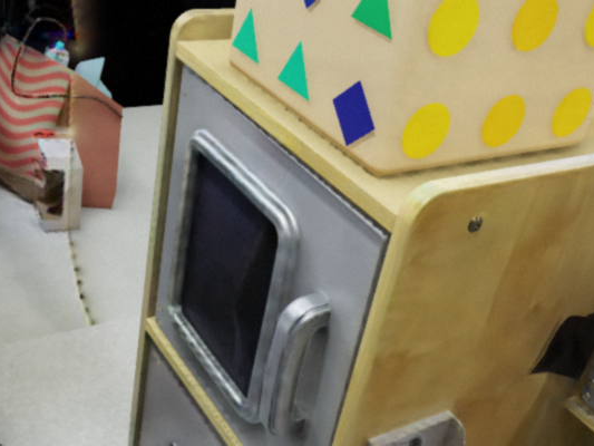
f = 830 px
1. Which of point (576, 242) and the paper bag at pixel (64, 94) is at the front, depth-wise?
Point (576, 242)
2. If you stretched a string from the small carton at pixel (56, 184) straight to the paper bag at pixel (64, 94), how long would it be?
Approx. 0.23 m
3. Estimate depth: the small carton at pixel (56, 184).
Approx. 2.10 m
